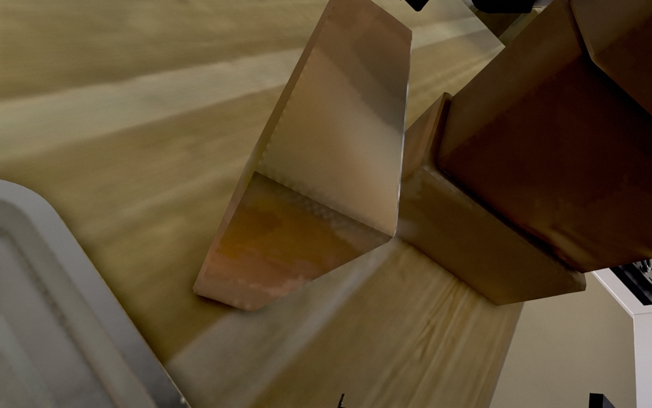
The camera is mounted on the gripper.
Prompt: I need to know: is the surface at <27, 229> nearer the camera than the orange box located at <317, 204> is? True or false?
Response: False

Prompt: Who's closer to the camera, the surface at <329, 169> or the surface at <489, 143>?
Response: surface at <329, 169>

Prompt: Compute the depth of the surface at <442, 193> in camera coordinates. I need it in cm. Number only.
Response: 22.4

